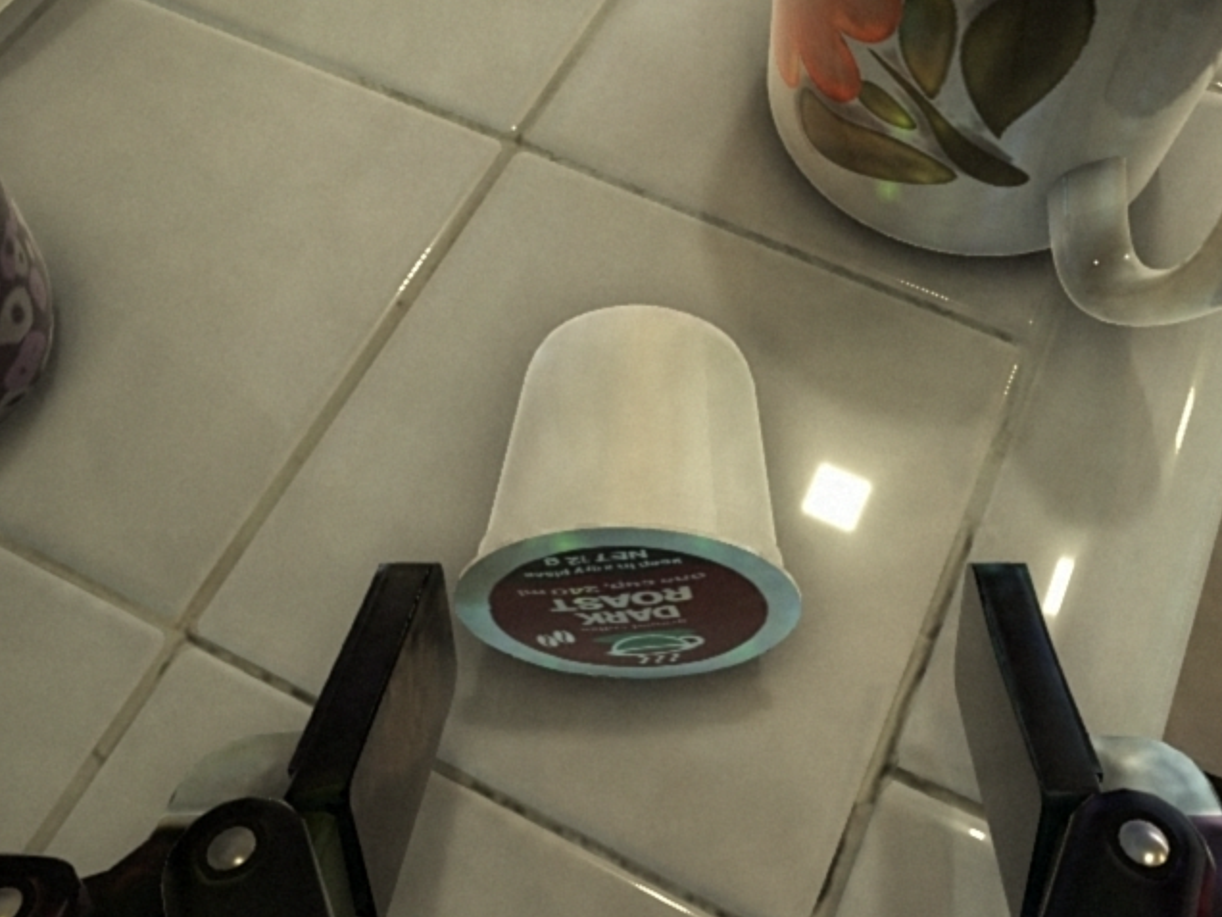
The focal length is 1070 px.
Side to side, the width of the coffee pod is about 41 mm.
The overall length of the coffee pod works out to 58 mm.
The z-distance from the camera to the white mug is 159 mm.
